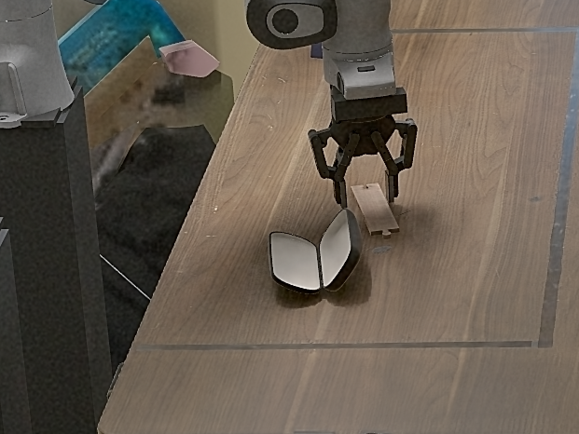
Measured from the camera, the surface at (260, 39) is 4.13 m away.
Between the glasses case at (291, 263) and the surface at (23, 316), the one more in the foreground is the glasses case at (291, 263).
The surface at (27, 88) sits 4.61 m from the camera.
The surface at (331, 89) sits 4.19 m from the camera.
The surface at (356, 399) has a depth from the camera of 3.77 m.
